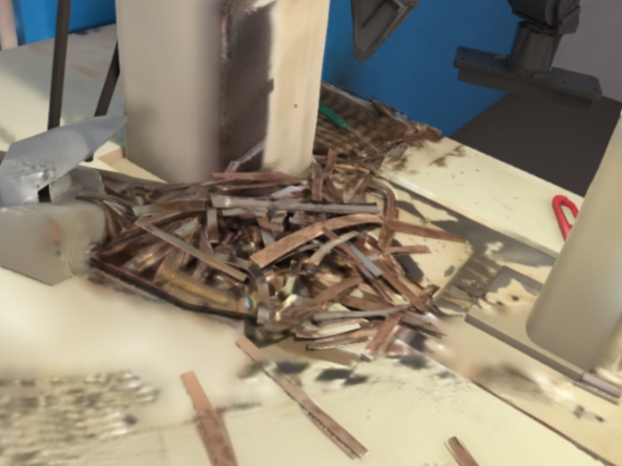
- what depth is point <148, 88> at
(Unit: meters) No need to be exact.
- That's 0.51 m.
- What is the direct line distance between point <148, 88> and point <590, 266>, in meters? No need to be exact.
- Around 0.36 m.
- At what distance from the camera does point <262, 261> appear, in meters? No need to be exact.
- That's 0.41 m.
